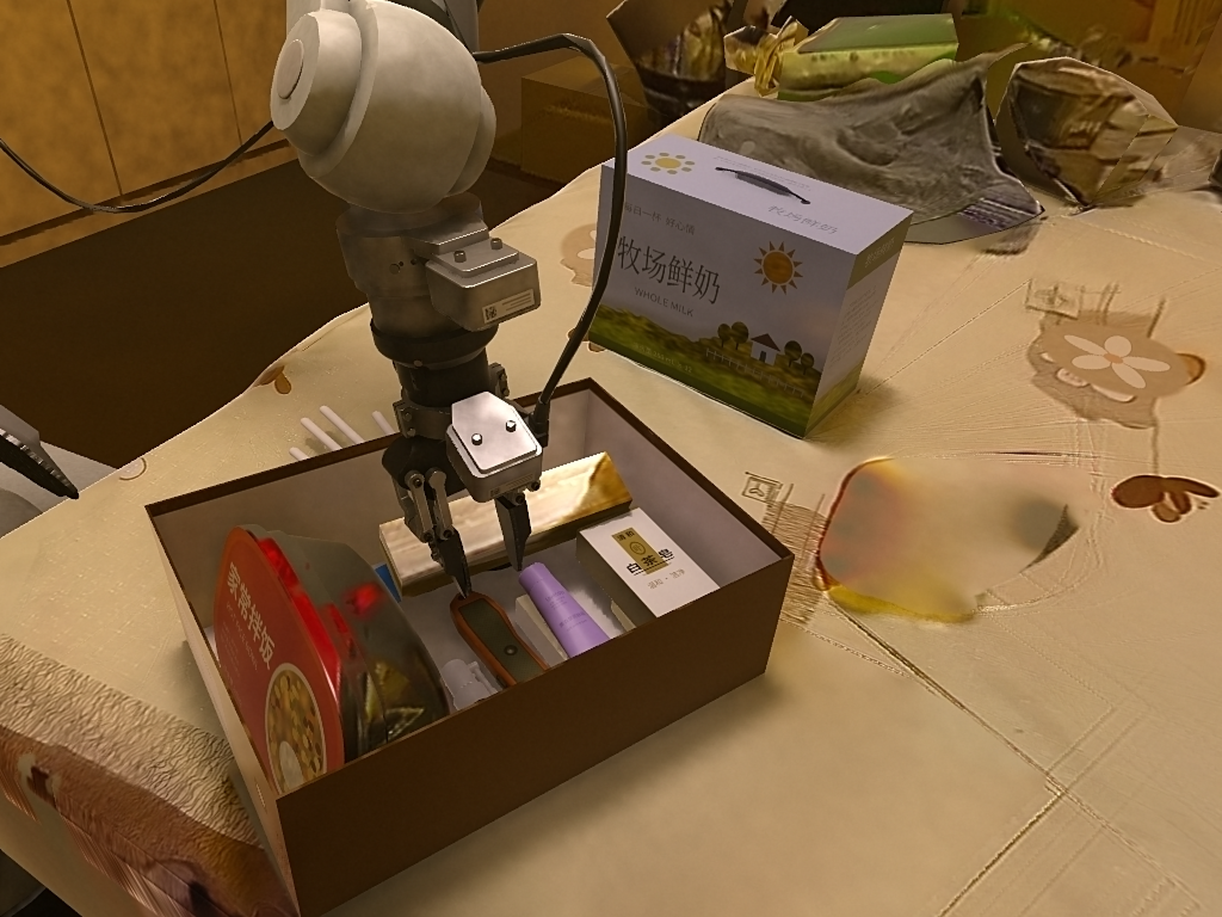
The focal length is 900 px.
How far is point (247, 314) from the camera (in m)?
2.073
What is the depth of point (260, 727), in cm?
56.3
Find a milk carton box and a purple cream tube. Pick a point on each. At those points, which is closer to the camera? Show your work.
Milk carton box: at (726, 307), depth ~ 87.7 cm
Purple cream tube: at (580, 625), depth ~ 62.5 cm
Depths: 62.5 < 87.7
Closer to the camera: purple cream tube
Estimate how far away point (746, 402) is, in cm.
91.5
